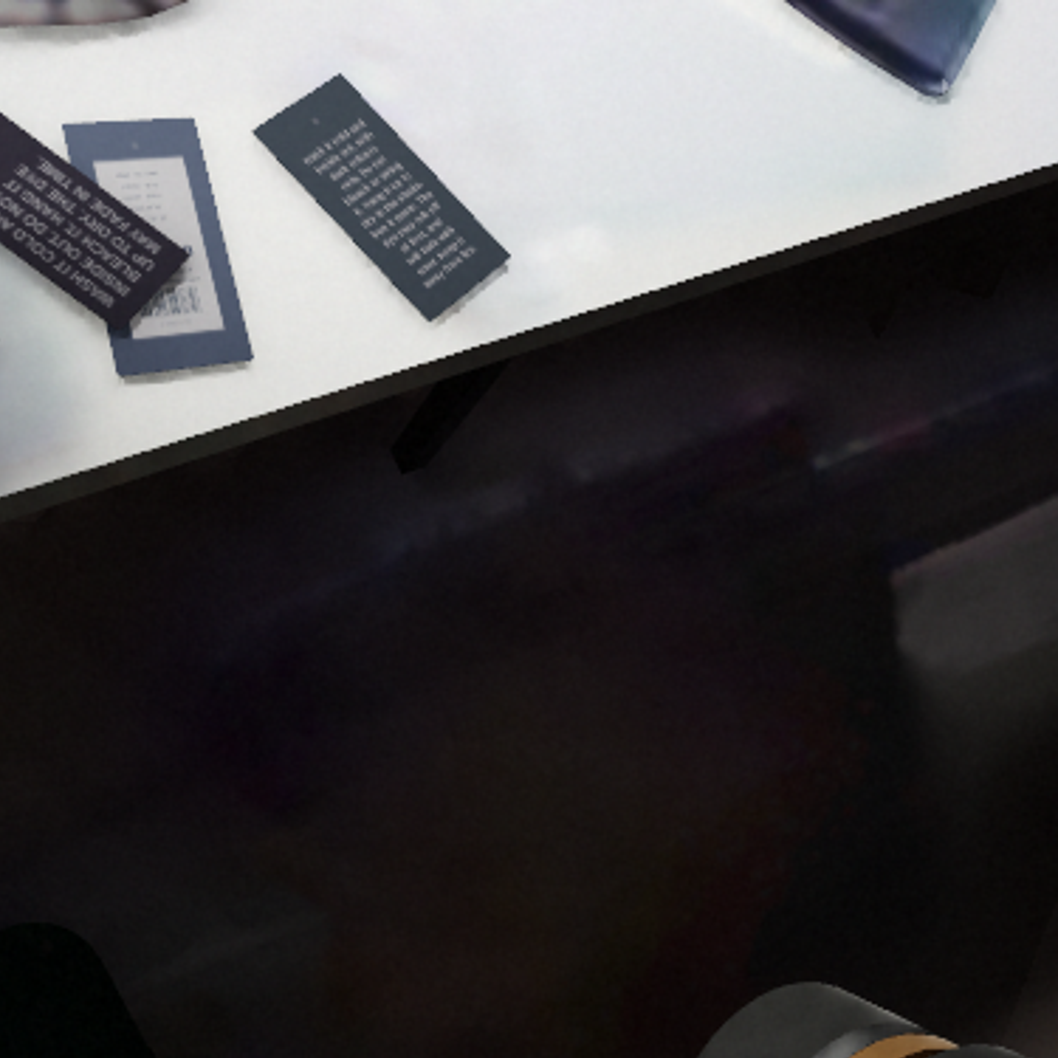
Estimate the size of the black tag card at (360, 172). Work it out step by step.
True span ≈ 12.0 cm
Opposite edges: (295, 101), (470, 290)
Span in pixels = √((470 − 295)² + (290 − 101)²) = 258 px
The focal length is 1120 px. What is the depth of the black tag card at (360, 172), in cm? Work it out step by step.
Depth = focal length × true span ÷ span in pixels = 1120 × 12.0 ÷ 258 = 52.1 cm
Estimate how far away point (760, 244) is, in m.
0.58
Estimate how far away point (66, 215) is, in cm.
47.2
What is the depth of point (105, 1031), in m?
1.00
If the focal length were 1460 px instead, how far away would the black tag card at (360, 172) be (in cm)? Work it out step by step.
Depth = focal length × true span ÷ span in pixels = 1460 × 12.0 ÷ 258 = 67.9 cm
